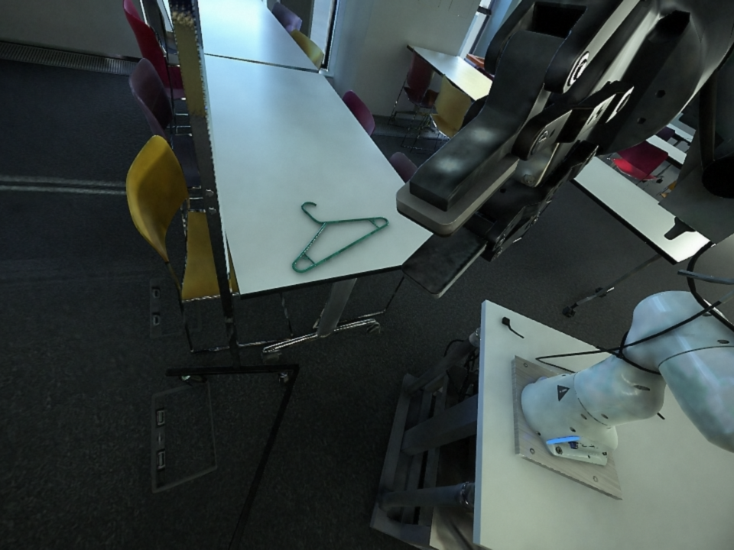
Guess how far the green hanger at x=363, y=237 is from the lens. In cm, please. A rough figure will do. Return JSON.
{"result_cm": 94}
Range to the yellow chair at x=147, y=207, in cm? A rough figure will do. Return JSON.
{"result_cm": 89}
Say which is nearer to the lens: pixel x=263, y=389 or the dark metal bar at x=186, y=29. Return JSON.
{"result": "dark metal bar at x=186, y=29"}
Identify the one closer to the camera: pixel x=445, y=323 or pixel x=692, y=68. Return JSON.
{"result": "pixel x=692, y=68"}
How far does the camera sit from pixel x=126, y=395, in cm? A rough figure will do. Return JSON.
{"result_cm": 111}
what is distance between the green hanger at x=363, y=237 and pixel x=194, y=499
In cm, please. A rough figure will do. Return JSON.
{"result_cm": 108}
